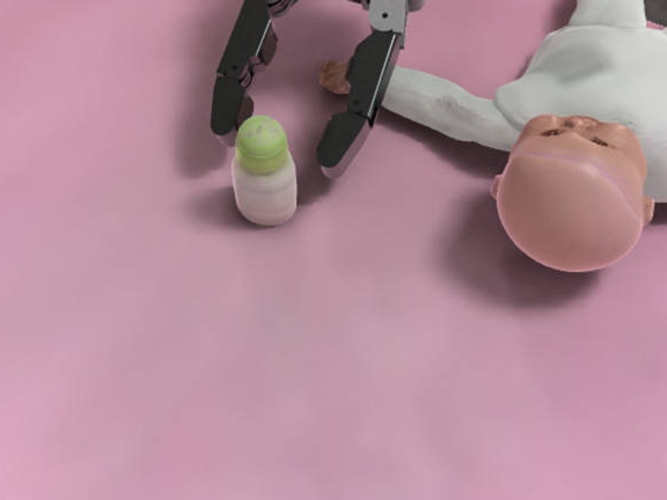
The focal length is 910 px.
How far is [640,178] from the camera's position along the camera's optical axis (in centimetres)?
70.5

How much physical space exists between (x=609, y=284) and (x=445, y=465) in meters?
0.21

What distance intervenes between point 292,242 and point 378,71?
0.528 ft

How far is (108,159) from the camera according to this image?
834 mm

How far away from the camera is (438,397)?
26.95 inches

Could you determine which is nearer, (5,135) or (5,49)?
(5,135)

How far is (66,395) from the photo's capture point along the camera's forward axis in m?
0.69

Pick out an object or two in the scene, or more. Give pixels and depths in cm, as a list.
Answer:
- baby doll [625, 144]: 69.7 cm
- white bottle [253, 192]: 75.0 cm

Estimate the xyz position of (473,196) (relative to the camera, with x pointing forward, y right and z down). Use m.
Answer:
(0.806, 0.123, -0.047)

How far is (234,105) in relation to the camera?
2.553 ft

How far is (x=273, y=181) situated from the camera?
2.429 feet

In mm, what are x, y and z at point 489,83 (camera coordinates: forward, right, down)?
(895, 152, -162)

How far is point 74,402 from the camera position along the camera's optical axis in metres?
0.68

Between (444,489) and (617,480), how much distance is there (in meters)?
0.12

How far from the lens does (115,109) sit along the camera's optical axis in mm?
874

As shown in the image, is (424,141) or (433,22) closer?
(424,141)

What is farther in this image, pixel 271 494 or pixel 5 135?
pixel 5 135

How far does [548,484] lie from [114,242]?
15.76 inches
